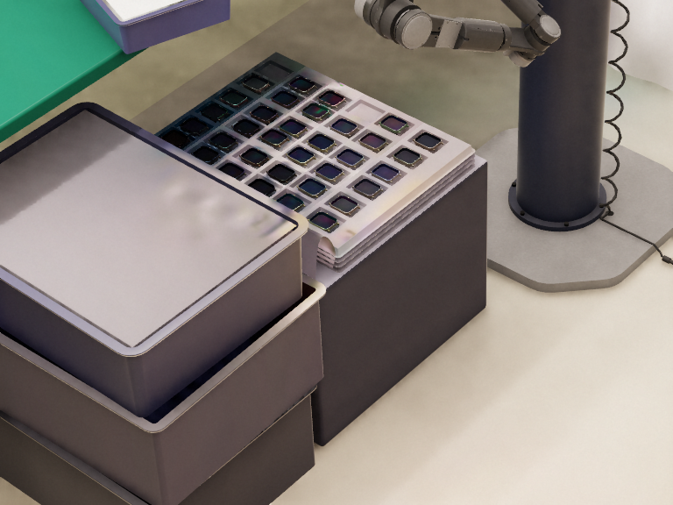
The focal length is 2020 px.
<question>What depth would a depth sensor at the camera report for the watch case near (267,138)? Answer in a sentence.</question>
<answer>The watch case near (267,138) is at a depth of 12.9 feet.</answer>
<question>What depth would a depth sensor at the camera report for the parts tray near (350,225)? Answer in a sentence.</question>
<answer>The parts tray near (350,225) is at a depth of 12.2 feet.</answer>
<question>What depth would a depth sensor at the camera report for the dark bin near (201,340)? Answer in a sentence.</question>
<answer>The dark bin near (201,340) is at a depth of 11.1 feet.</answer>
